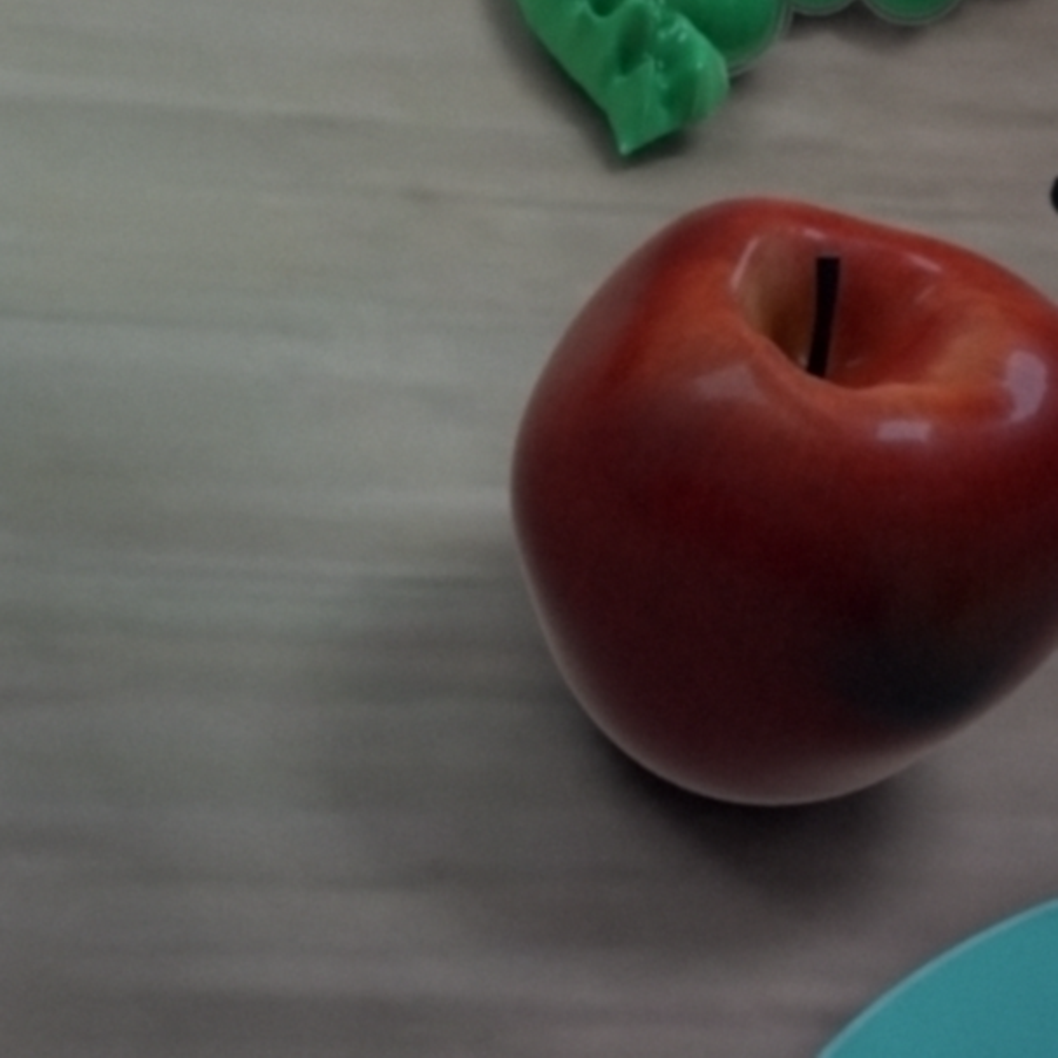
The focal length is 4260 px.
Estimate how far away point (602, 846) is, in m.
0.546
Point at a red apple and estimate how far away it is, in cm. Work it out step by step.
Location: (861, 494)
Edge pixels: (783, 199), (783, 803)
Apparent size = 803 - 199 = 604 px
True size ≈ 7.6 cm
Distance = focal length × true size / apparent size = 4260 × 7.6 / 604 = 53.6 cm
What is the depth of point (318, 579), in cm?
57.3
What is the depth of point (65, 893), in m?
0.525
